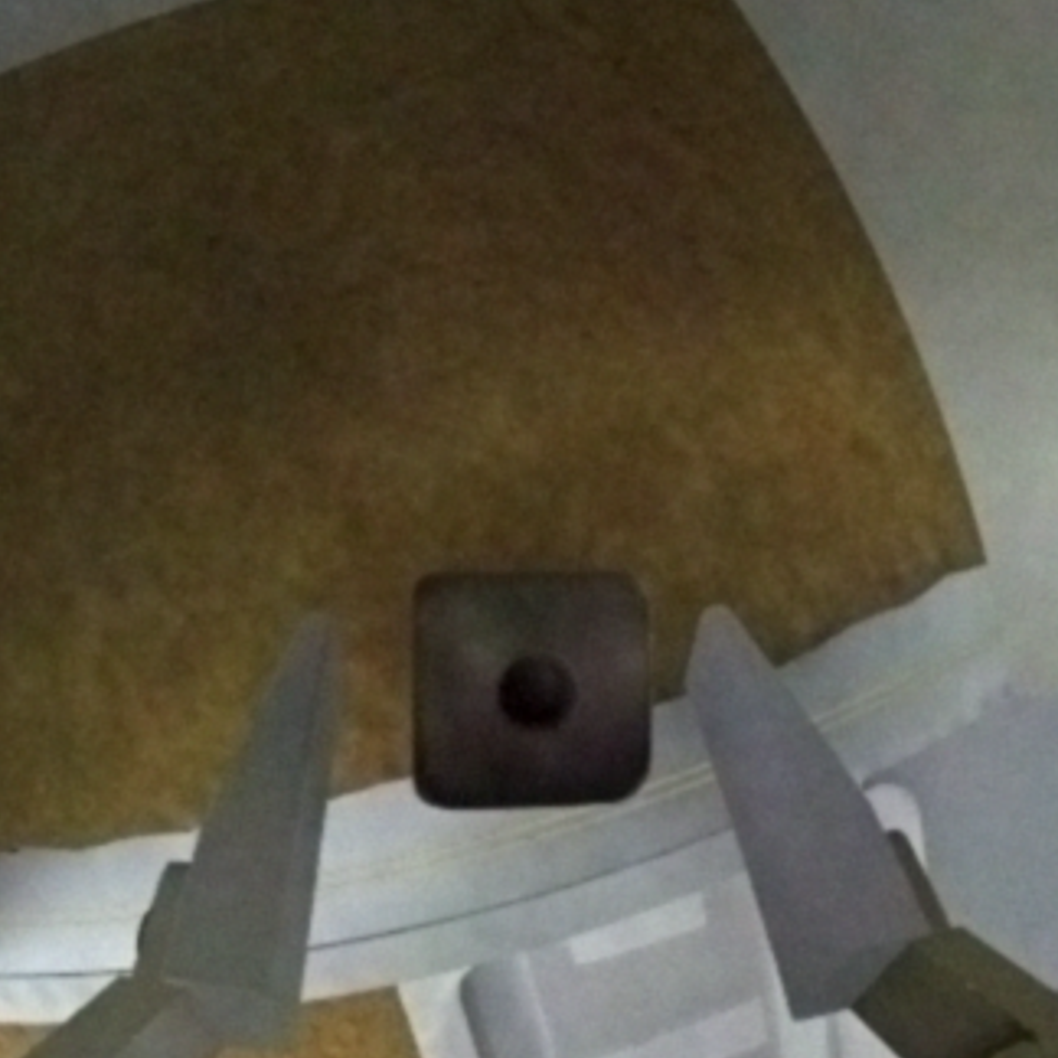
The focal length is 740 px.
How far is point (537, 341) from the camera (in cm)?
22.6
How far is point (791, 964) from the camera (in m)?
0.069
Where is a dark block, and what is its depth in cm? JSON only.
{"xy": [576, 667], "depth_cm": 10.3}
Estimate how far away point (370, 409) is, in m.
0.221
